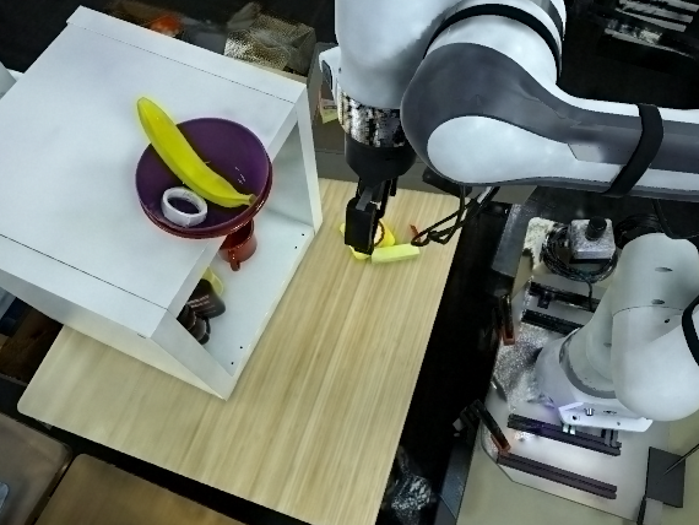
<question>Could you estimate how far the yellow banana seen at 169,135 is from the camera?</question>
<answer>Roughly 63.7 cm.</answer>
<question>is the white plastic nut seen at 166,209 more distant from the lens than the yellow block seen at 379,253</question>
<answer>No.</answer>
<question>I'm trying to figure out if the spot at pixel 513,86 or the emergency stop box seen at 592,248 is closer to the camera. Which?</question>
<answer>The spot at pixel 513,86.</answer>
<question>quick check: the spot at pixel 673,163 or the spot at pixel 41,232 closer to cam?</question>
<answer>The spot at pixel 673,163.</answer>
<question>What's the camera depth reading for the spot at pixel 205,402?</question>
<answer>Roughly 101.0 cm.</answer>
